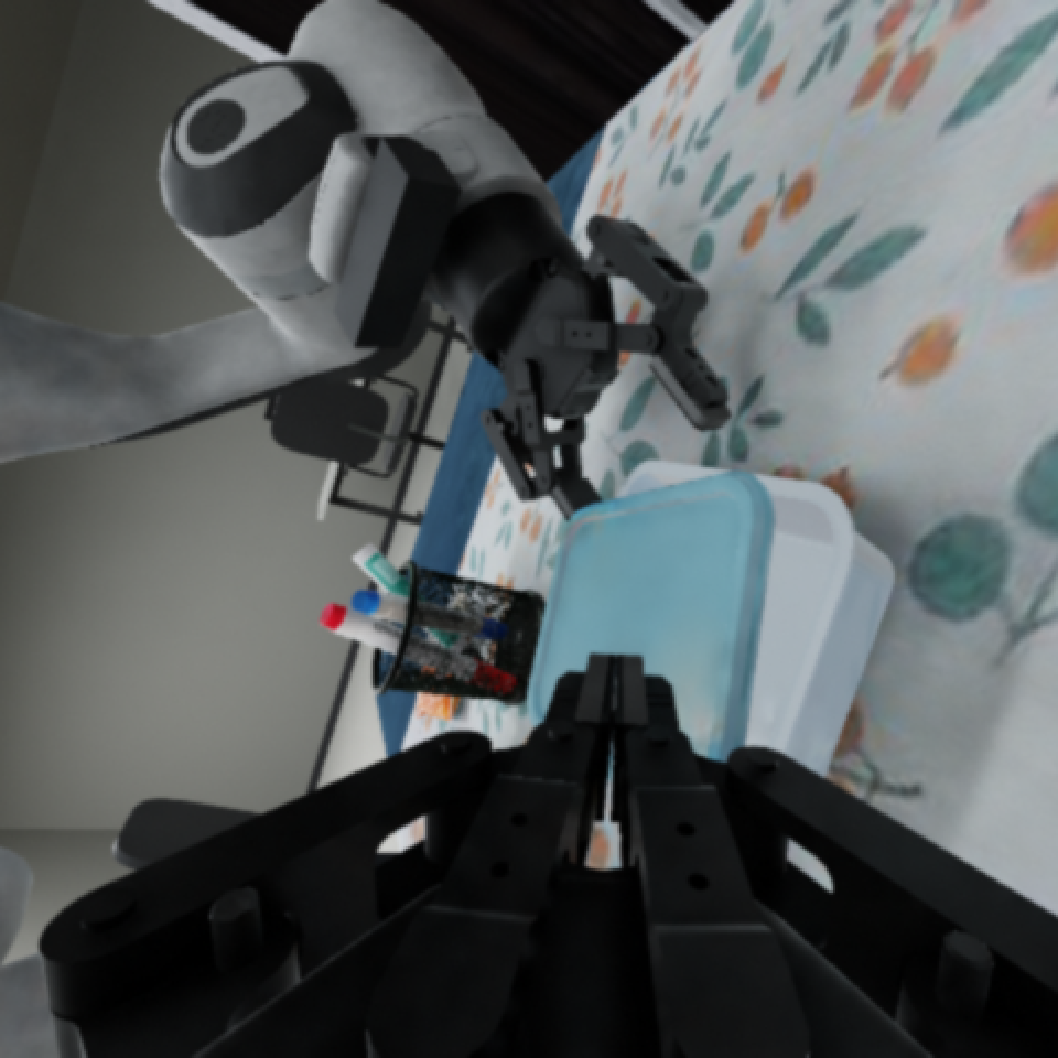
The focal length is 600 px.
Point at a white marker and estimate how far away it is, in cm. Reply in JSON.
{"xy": [342, 620], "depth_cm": 33.9}
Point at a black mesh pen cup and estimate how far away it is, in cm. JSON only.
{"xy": [424, 682], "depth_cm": 38.3}
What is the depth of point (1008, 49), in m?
0.21
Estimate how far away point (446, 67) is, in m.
0.32
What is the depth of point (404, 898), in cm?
9.7
